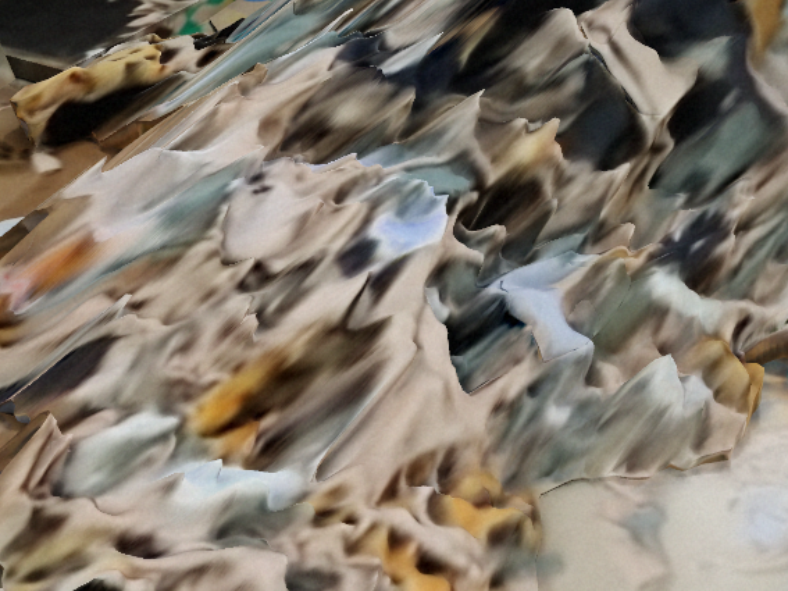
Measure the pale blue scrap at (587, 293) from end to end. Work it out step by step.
Actual size ≈ 6.1 cm
Opposite edges: (519, 321), (630, 276)
Size in pixels = √((630 − 519)² + (321 − 276)²) = 120 px
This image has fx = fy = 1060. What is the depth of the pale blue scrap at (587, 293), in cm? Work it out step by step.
Depth = focal length × actual size / size in pixels = 1060 × 6.1 / 120 = 53.9 cm
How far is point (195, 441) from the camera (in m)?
0.50
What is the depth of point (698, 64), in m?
0.55
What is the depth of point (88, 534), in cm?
47.3
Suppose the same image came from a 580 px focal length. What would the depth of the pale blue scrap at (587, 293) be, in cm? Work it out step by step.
Depth = focal length × actual size / size in pixels = 580 × 6.1 / 120 = 29.5 cm
